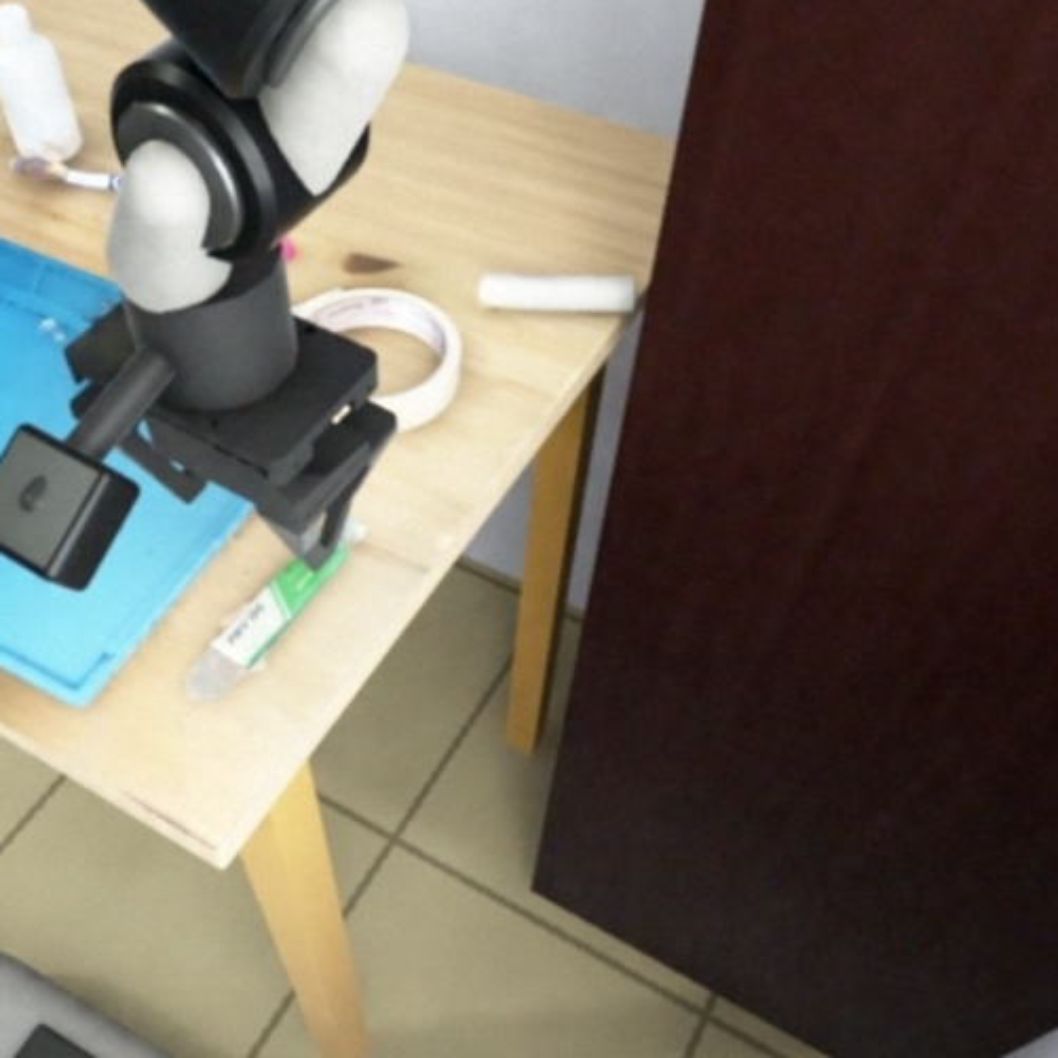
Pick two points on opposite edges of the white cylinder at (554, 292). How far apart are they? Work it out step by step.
Actual size ≈ 9.2 cm
Endpoints: (479, 290), (635, 295)
Size in the image = √((635 - 479)² + (295 - 290)²) = 156 px
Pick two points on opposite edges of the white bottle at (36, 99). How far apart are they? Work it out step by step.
Actual size ≈ 4.4 cm
Endpoints: (4, 110), (67, 89)
Size in the image = √((67 - 4)² + (110 - 89)²) = 66 px
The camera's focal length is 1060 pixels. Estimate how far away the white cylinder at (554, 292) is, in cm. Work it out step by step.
Distance from the camera = focal length · actual size / size in the image = 1060 · 9.2 / 156 = 62.5 cm
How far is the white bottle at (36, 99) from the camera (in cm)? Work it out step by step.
Distance from the camera = focal length · actual size / size in the image = 1060 · 4.4 / 66 = 70.7 cm
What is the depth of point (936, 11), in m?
0.407
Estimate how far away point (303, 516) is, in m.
0.380
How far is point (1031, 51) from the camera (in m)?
0.400
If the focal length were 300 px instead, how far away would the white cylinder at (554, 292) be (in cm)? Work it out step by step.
Distance from the camera = focal length · actual size / size in the image = 300 · 9.2 / 156 = 17.7 cm
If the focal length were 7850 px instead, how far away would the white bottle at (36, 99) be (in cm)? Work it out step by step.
Distance from the camera = focal length · actual size / size in the image = 7850 · 4.4 / 66 = 523.3 cm
